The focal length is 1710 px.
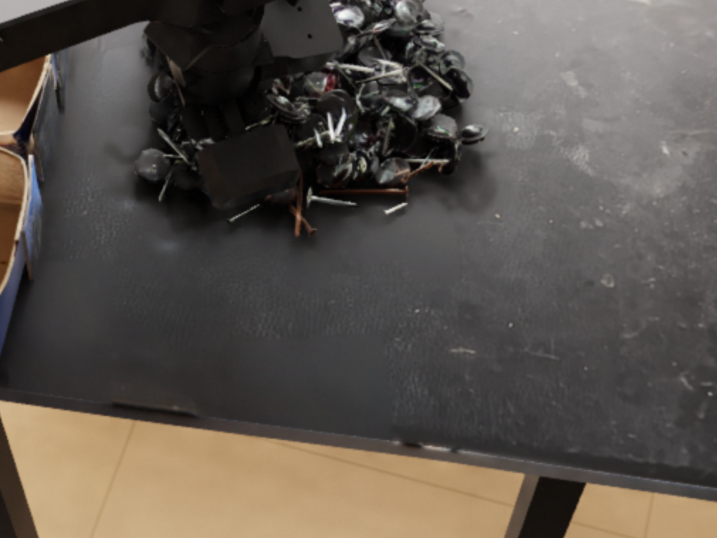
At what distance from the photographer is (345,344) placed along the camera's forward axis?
4.039 ft

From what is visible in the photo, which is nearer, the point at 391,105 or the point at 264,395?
the point at 264,395

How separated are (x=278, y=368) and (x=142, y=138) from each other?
0.221 m

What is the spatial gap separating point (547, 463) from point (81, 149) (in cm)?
42.4

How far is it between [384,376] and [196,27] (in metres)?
0.320

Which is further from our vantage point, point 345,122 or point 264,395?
point 345,122

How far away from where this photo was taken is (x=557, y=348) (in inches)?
48.71

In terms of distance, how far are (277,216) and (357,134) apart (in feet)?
0.297

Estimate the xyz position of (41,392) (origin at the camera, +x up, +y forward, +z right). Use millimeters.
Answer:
(-86, 1205, -220)

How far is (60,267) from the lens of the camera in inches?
49.27

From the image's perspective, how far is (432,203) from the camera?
129.3 cm

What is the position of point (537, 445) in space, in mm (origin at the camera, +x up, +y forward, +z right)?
(-123, 1199, 125)

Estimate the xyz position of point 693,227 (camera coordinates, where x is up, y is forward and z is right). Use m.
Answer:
(0.031, 1.293, 0.255)

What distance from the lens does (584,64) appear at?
1.365 m

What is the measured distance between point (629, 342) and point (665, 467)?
0.326 ft

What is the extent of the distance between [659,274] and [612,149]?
11.4 cm

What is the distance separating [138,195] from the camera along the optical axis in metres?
1.285

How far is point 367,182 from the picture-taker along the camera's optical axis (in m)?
1.300

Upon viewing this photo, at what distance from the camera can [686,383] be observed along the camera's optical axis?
4.026ft

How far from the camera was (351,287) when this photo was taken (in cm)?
125.4
